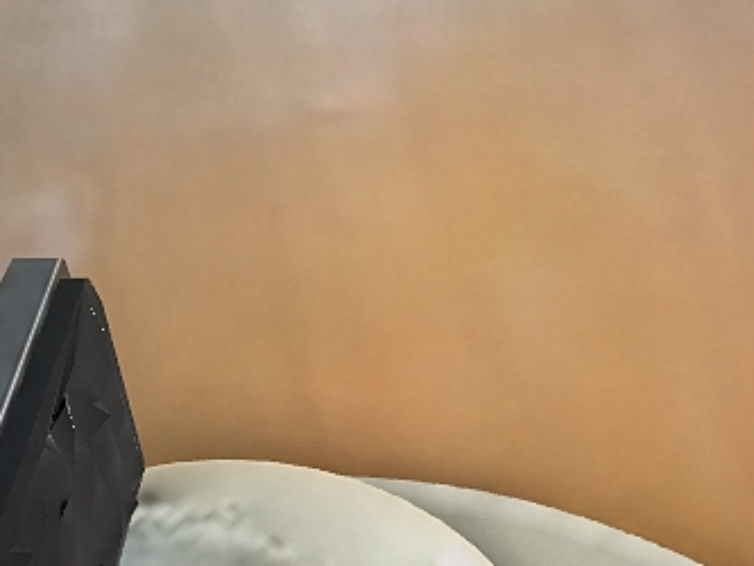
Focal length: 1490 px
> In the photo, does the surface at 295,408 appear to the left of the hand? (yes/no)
Yes
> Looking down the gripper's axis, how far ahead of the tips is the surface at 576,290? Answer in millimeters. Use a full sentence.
Looking down the gripper's axis, the fingertips are behind the surface at 576,290 by 62 millimeters.
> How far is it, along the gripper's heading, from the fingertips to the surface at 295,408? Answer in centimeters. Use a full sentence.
To be level with the surface at 295,408, the gripper must still advance 5.0 centimeters.
